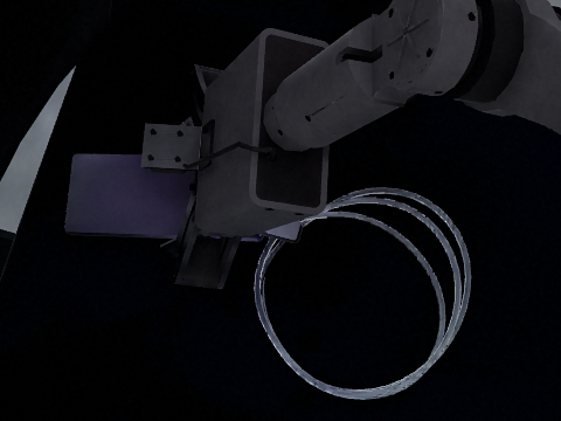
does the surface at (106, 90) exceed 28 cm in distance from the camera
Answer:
yes
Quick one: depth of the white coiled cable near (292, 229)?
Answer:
62.6 cm
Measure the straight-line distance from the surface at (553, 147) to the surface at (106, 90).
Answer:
34.6 cm
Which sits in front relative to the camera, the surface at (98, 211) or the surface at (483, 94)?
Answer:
the surface at (483, 94)
